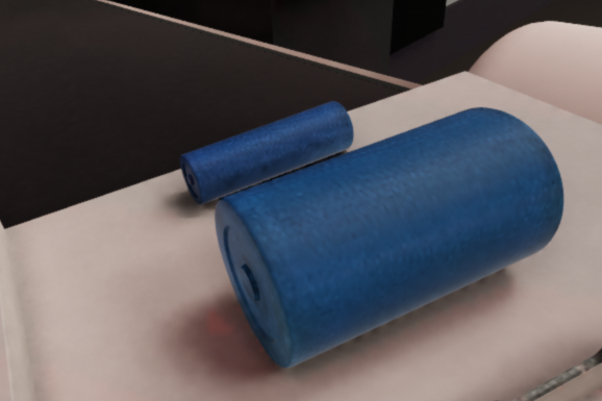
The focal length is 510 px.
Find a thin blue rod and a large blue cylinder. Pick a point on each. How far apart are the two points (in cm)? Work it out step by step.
Thin blue rod: pixel (260, 157), depth: about 14.0 cm
Large blue cylinder: pixel (467, 224), depth: about 8.8 cm
Offset across the image: about 3.7 cm
Depth offset = 14.0 - 8.8 = 5.2 cm
Total distance = sqrt(offset across the image^2 + depth offset^2) = sqrt(3.7^2 + 5.2^2) = 6.4 cm
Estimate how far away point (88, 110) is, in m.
0.221
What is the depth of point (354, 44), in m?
0.417
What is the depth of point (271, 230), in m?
0.082
